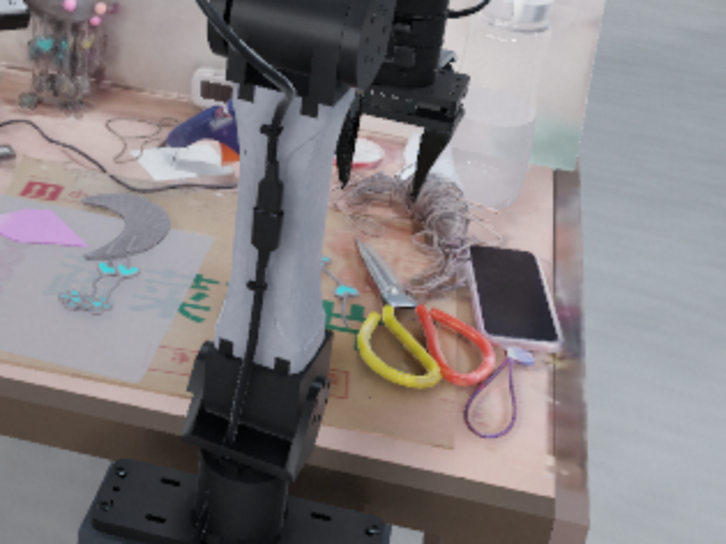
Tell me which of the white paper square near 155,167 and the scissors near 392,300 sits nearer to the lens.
the scissors

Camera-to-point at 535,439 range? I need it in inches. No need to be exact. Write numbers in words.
forty-two inches

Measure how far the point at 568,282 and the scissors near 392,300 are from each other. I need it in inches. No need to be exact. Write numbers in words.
eight inches

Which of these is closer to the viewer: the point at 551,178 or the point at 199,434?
the point at 199,434

